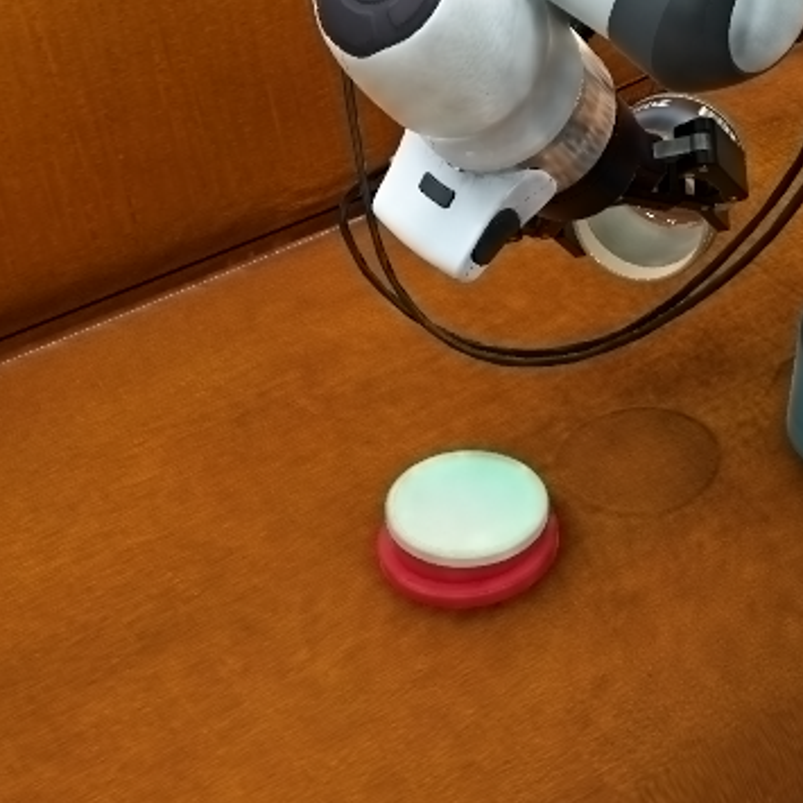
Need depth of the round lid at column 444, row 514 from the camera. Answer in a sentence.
Along the camera's viewing axis, the round lid at column 444, row 514 is 1.133 m out.
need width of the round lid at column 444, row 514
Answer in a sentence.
Side to side, the width of the round lid at column 444, row 514 is about 0.085 m.
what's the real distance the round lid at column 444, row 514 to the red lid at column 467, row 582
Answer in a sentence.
Measured in 3D, the distance from the round lid at column 444, row 514 to the red lid at column 467, row 582 is 0.038 m.
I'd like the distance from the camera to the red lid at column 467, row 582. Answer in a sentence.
The z-distance from the camera to the red lid at column 467, row 582 is 1.121 m.
